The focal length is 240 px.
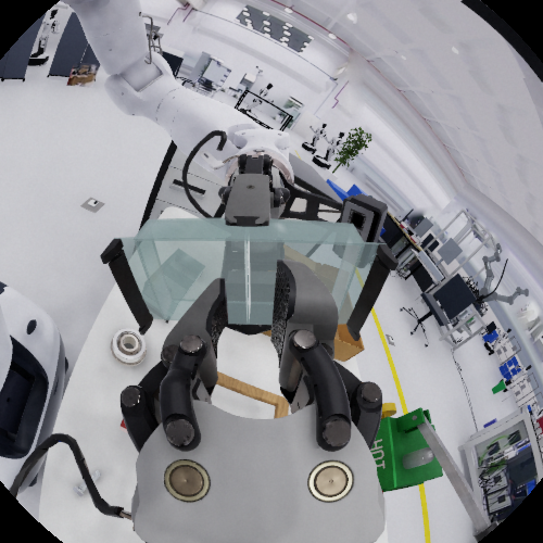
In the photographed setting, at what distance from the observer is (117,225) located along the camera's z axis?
123.9cm

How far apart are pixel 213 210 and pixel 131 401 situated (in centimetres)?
76.1

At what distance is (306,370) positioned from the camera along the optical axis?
7.0cm

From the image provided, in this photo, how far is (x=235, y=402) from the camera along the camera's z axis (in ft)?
1.081

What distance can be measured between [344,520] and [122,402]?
0.080 meters

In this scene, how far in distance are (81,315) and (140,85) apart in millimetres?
959

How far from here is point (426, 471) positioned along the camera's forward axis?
18.1 cm

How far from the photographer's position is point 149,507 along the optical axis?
0.034 meters

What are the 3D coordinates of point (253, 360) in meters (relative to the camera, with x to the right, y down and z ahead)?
(-0.033, 0.161, 0.409)

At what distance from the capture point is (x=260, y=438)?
55mm

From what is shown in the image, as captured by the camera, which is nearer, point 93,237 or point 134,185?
point 93,237

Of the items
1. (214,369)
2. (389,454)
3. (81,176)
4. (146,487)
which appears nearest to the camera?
(146,487)

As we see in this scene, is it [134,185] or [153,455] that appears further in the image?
[134,185]

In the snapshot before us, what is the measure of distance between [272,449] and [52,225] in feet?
5.113

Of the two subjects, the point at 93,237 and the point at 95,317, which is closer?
the point at 95,317

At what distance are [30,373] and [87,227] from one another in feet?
3.078

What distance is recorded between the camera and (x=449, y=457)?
140 mm

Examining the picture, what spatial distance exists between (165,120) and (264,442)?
399 mm

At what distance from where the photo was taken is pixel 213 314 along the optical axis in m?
0.099

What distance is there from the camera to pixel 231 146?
0.261m

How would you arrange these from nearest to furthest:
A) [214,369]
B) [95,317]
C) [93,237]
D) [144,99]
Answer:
[214,369]
[144,99]
[95,317]
[93,237]

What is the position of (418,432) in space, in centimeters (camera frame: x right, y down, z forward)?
(20.5, 22.5, 22.9)

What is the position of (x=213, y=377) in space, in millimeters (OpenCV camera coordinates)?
(-25, 45, 92)
